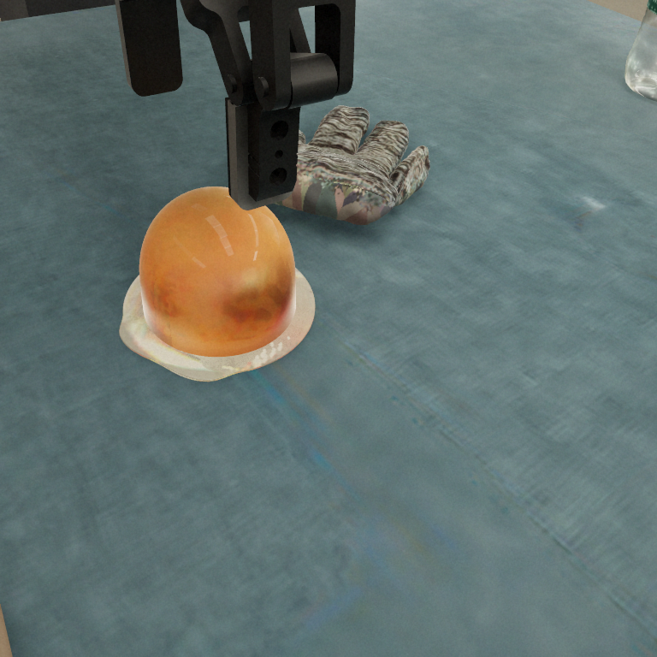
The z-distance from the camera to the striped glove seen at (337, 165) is 34 centimetres.
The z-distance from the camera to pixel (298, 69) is 16 centimetres.
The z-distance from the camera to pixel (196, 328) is 27 centimetres.
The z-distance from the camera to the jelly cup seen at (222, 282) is 26 centimetres.
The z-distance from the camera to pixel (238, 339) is 27 centimetres.
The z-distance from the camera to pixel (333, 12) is 16 centimetres.
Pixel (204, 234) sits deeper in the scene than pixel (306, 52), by 7 centimetres.
